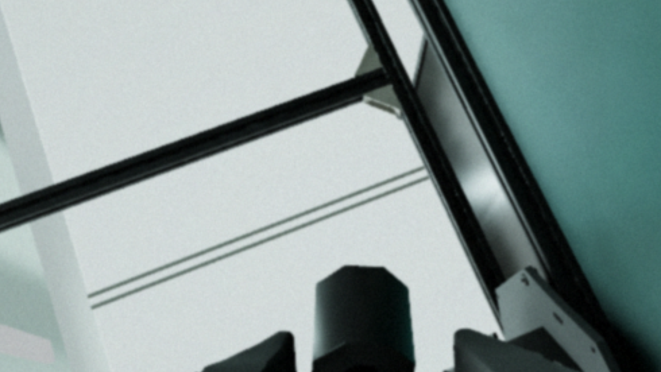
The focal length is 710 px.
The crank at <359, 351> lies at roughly 0.148 m from the camera.
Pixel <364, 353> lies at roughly 0.149 m from the camera.
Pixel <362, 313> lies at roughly 0.153 m from the camera.
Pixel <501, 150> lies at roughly 0.488 m from the camera.
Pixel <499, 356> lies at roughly 0.133 m from the camera.
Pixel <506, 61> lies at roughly 0.457 m from the camera.
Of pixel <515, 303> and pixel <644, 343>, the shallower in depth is pixel <644, 343>.
